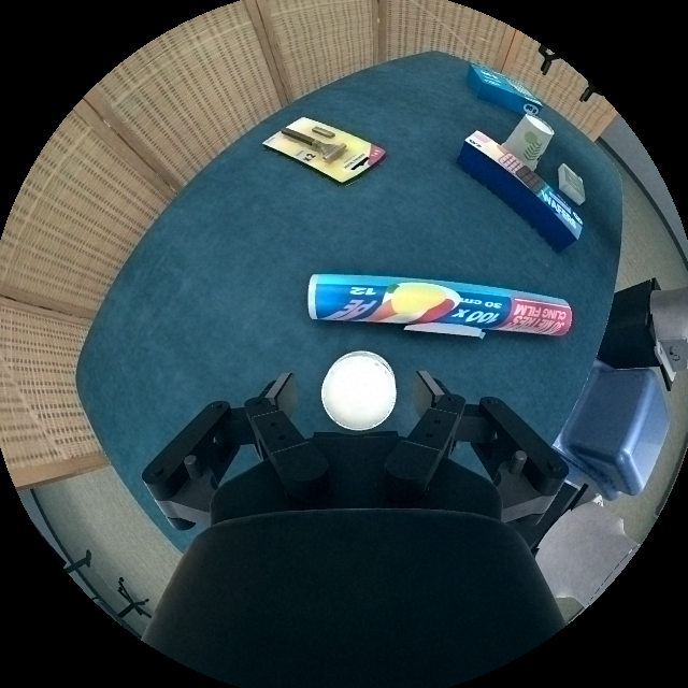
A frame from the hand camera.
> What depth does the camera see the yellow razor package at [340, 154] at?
Roughly 28.2 centimetres.
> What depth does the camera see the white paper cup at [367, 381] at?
Roughly 17.3 centimetres.
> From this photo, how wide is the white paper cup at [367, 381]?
Roughly 5.2 centimetres.
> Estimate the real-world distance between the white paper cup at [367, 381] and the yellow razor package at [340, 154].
Roughly 31.8 centimetres.
